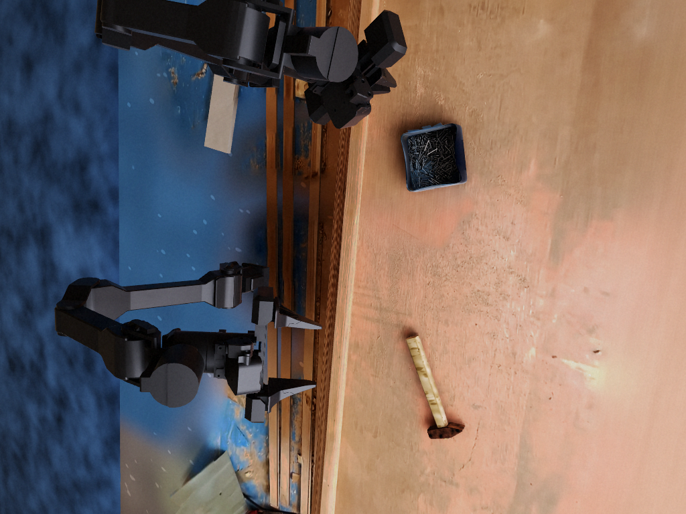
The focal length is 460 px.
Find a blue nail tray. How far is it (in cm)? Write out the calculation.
Pixel: (461, 156)
Edge pixels: (430, 125), (437, 188)
Apparent span = sqrt((437 - 430)^2 + (188 - 125)^2) = 63 px
Real span: about 11.1 cm
Distance = focal length * real span / apparent span = 460 * 11.1 / 63 = 81.0 cm
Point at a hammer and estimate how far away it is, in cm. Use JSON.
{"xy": [435, 432], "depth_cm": 88.9}
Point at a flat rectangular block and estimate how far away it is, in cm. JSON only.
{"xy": [224, 104], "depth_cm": 147.1}
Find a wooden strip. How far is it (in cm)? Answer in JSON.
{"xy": [291, 125], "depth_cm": 134.9}
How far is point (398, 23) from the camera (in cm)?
58.7
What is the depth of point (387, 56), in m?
0.58
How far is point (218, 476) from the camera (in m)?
1.67
